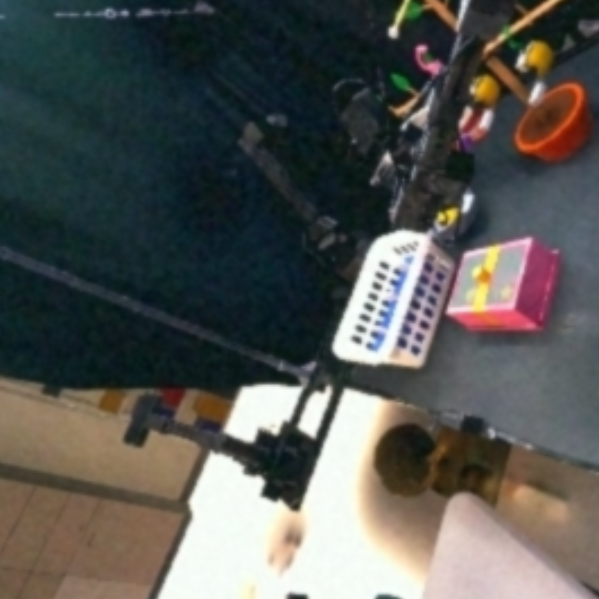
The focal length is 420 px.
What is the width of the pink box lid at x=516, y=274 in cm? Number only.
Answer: 14.5
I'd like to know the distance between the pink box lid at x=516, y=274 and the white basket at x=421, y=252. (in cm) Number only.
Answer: 19.6
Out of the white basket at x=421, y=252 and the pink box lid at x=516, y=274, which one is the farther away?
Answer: white basket
